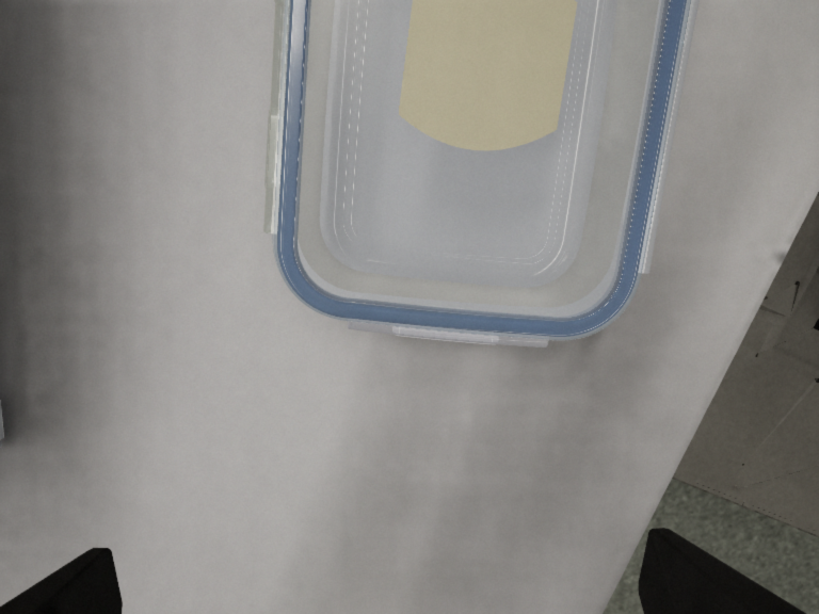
Input: Gripper needs to go left or right to reach pixel <559, 86>?
Output: right
Input: Gripper needs to go left or right to reach pixel <456, 25>?
Output: right
Input: Gripper needs to go left or right to reach pixel <471, 70>?
Output: right
Input: on the wrist cam picture how far up or down is pixel <559, 86> from where the fingers aim
Give it in cm.
Output: Target offset 7.2 cm up.
Input: Let me know the depth of pixel <559, 86>. Give it in cm.
Output: The depth is 14.4 cm.
Input: how far up or down should you move the gripper, in its own frame, to line up on pixel <456, 25>? Give it in cm.
Output: 8.5 cm up.
